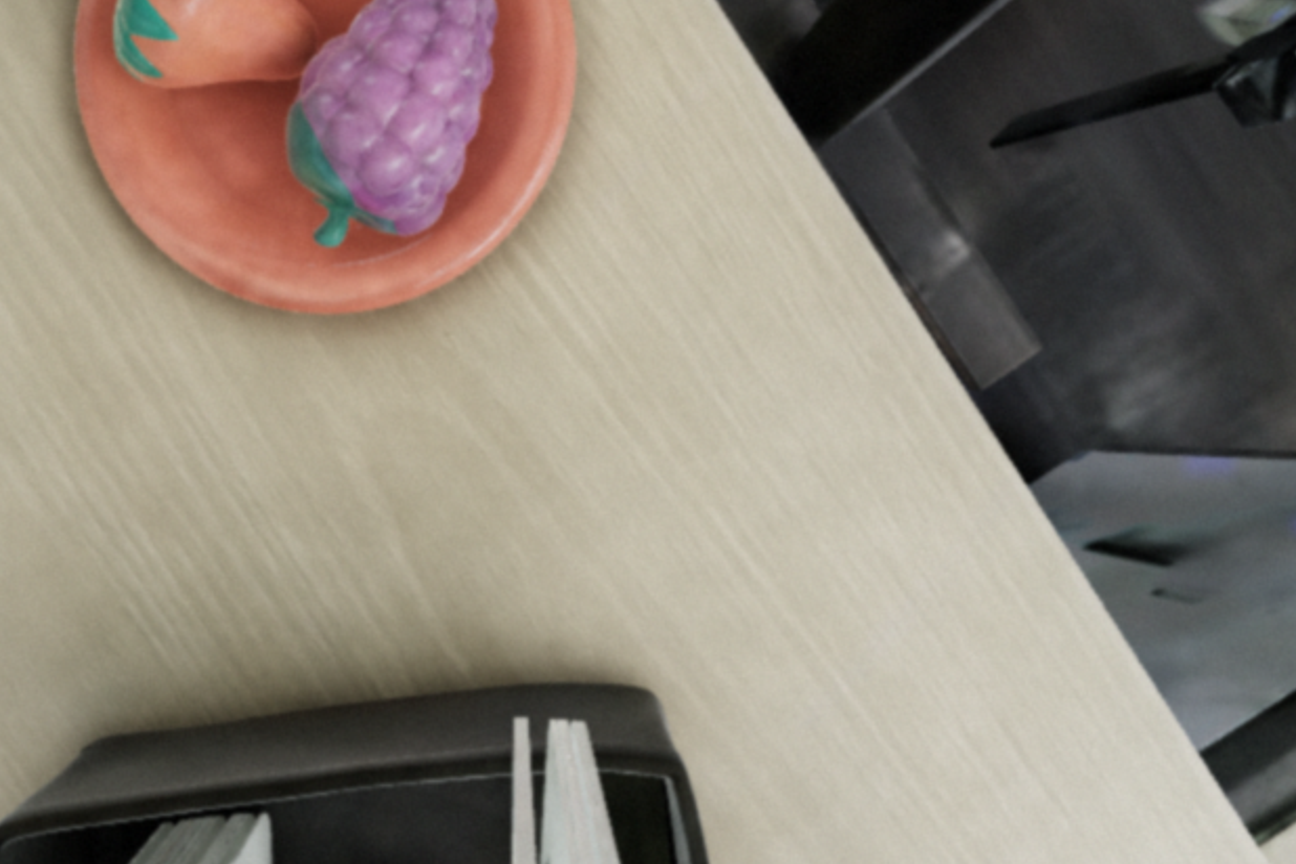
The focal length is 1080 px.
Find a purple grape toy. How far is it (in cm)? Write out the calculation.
Position in the image: (397, 55)
Edges: (306, 65), (477, 122)
Apparent size = sqrt((477 - 306)**2 + (122 - 65)**2) = 180 px
Actual size ~ 4.4 cm
Depth = focal length * actual size / apparent size = 1080 * 4.4 / 180 = 26.4 cm
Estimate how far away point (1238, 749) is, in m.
0.501
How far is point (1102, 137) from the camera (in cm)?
101.5
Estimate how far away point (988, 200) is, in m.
1.019
